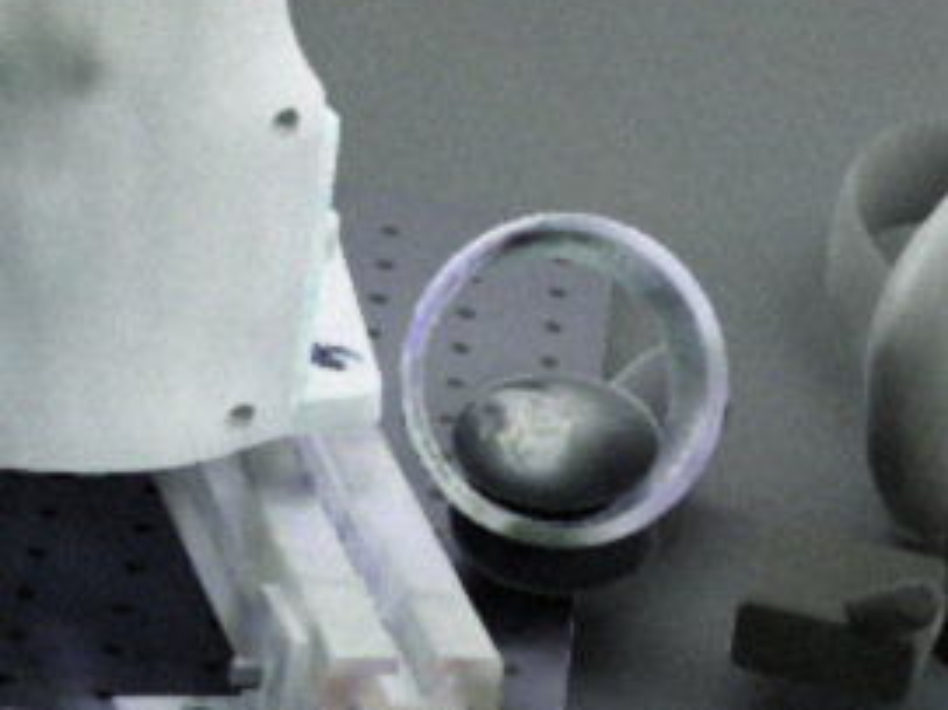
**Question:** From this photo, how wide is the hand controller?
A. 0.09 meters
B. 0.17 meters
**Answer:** A. 0.09 meters

